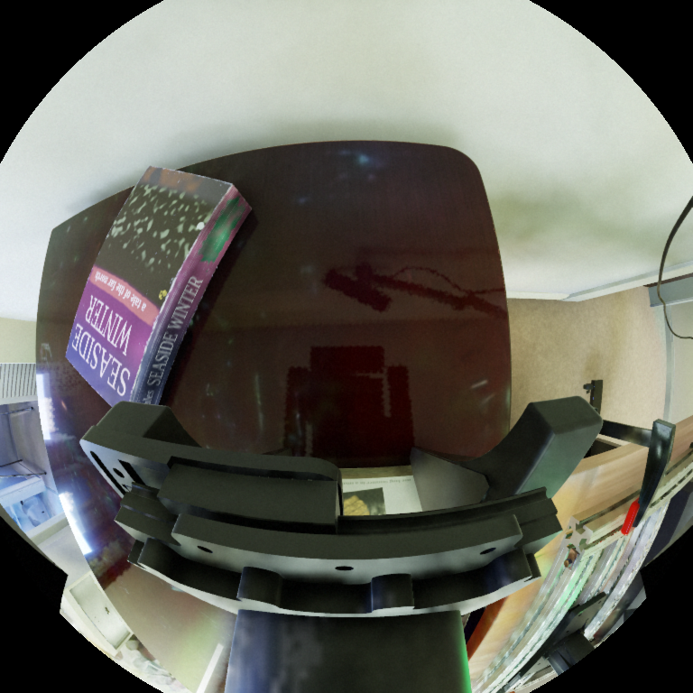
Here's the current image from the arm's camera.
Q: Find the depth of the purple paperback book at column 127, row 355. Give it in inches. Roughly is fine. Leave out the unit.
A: 5
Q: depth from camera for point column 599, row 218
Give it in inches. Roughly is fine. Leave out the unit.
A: 11
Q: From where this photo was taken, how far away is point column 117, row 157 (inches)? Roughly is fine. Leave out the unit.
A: 6
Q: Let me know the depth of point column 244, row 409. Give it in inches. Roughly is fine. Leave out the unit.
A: 6
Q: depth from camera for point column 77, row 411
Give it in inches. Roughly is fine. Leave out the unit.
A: 6
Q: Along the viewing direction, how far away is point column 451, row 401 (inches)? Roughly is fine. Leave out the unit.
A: 6
